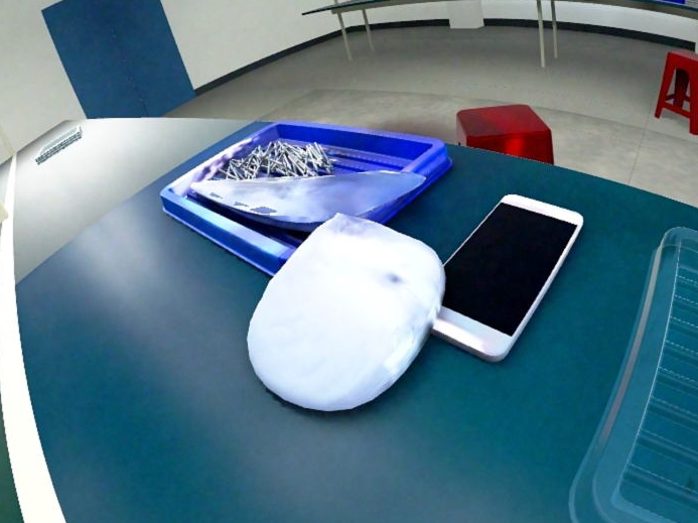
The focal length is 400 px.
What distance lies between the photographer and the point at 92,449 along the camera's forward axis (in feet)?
0.698

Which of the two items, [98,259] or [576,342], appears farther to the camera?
[98,259]

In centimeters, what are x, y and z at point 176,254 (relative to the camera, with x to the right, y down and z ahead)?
(-17.4, -0.8, 37.7)

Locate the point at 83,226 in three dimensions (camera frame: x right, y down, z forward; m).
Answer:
(-0.410, -0.056, 0.521)

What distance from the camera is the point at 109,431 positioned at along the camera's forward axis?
0.732 ft

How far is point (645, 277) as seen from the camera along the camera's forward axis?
0.221 metres

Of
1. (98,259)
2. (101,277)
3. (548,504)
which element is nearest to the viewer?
(548,504)

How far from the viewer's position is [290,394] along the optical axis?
0.206m

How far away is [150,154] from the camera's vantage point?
0.705 metres

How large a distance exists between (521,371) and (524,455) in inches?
1.97

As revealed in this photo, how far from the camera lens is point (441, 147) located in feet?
1.207

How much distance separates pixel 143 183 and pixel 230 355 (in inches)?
17.65

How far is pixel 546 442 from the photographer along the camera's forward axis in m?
0.165

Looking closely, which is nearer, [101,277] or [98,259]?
[101,277]

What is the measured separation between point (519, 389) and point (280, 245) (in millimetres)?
196

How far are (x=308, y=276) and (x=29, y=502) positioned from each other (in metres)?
0.265

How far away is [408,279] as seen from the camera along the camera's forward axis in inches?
9.03

